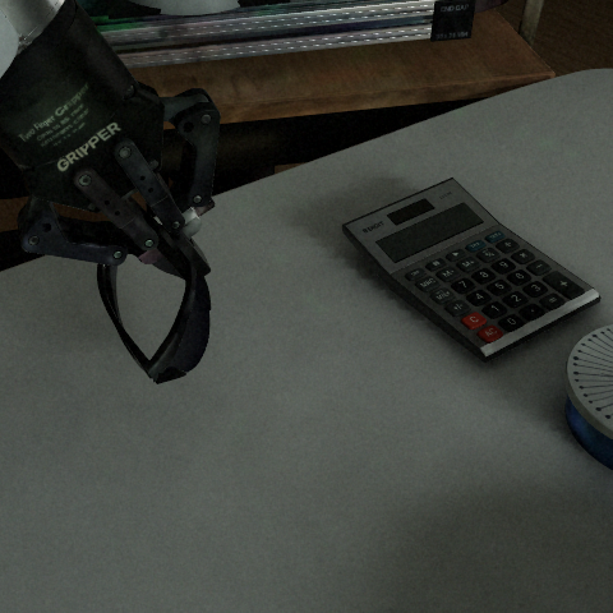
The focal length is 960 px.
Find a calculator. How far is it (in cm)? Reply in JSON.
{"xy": [436, 275], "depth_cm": 63.0}
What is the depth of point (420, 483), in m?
0.514
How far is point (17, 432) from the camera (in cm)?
56.2
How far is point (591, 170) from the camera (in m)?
0.742
